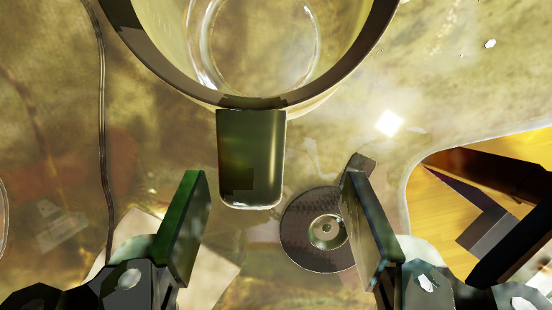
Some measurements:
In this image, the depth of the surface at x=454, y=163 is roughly 78.8 centimetres.
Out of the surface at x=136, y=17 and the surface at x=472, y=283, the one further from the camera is the surface at x=472, y=283.
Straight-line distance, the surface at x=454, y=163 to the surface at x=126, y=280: 97.3 centimetres.
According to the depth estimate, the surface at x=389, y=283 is 6.2 centimetres from the camera.
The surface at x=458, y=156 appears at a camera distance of 79.1 centimetres.
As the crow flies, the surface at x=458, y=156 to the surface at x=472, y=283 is 41.7 centimetres.
